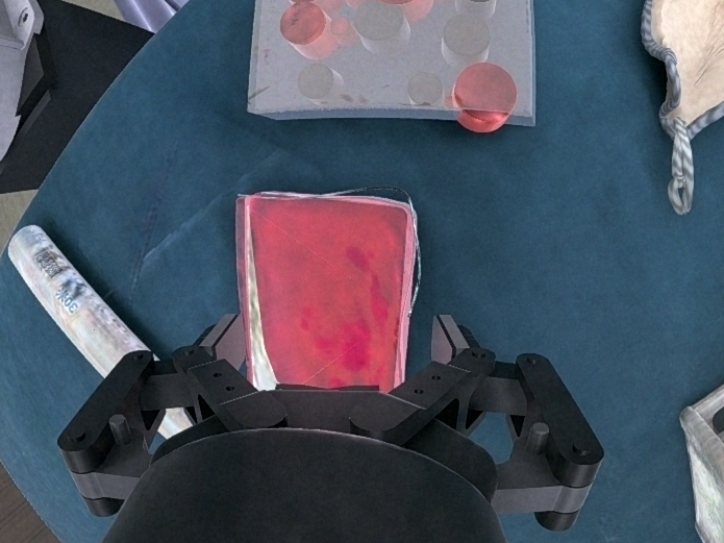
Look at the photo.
1. Estimate the real-world distance between the spot at pixel (75, 56) and the spot at pixel (476, 429). In cm, please.
42.5
2. Quick one: the white long roll at (71, 297) or the spot at pixel (608, 180), which is farther out from the camera?
white long roll at (71, 297)
3. Range to the spot at pixel (430, 276)? In cm, please.
19.3
4. Give me the range from the camera to the spot at pixel (476, 429). In cm, please.
20.7
5. From the camera's point of view, is the spot at pixel (172, 219) more than 13 cm away?
yep
6. Check: the spot at pixel (75, 56) nearer than 10 cm to camera?
nope
7. Checking: how far is the white long roll at (71, 297) from the spot at pixel (430, 276)? In cm, please.
22.5
